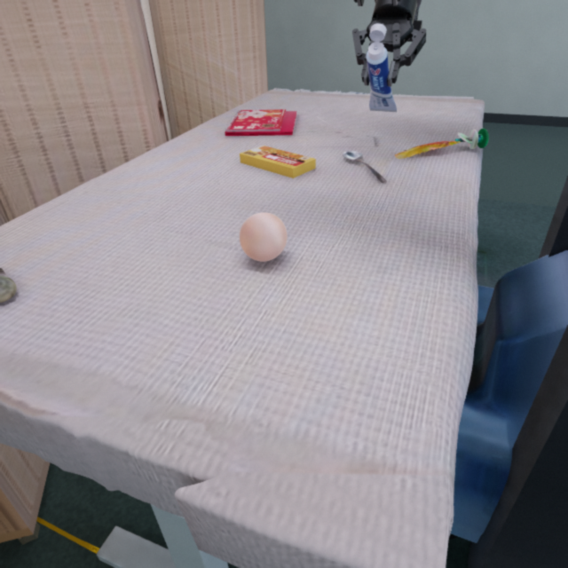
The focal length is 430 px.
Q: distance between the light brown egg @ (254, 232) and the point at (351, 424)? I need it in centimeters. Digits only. 26.9
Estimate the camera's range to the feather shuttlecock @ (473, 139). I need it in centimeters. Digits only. 91.3
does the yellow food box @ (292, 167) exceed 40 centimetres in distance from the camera Yes
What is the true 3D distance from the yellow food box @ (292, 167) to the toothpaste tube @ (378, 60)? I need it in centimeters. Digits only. 23.0
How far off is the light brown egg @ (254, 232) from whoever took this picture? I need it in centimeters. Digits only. 53.4
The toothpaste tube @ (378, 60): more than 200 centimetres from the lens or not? No
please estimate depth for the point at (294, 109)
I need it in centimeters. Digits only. 128.2
